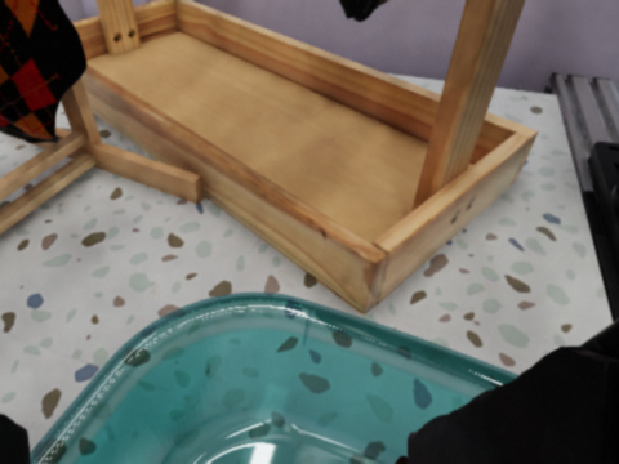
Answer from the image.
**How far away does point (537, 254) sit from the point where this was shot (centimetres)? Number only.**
38.6

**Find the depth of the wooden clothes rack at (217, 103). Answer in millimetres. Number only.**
541

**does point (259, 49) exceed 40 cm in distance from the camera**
yes

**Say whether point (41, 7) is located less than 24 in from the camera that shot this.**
yes

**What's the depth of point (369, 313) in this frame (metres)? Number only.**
0.333

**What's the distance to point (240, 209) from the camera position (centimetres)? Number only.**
38.3

